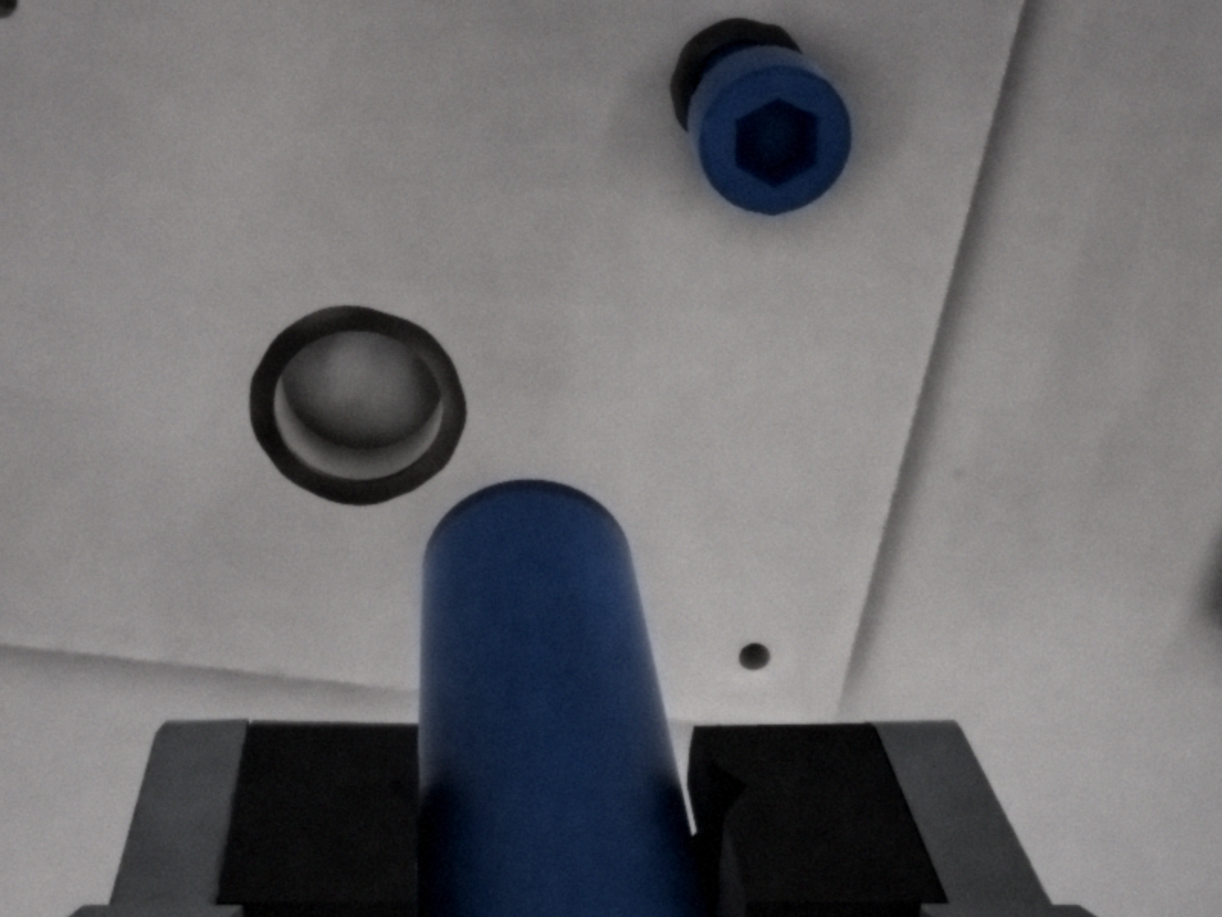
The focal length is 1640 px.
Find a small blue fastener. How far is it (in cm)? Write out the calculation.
Position in the image: (792, 147)
Opposite edges: (752, 212), (785, 47)
Apparent span = sqrt((785 - 752)^2 + (212 - 47)^2) = 168 px
Physical span ≈ 1.4 cm
Distance = focal length * physical span / apparent span = 1640 * 1.4 / 168 = 13.7 cm
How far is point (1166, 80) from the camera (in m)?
0.160
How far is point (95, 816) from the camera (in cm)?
19.8
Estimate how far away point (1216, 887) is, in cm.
20.0
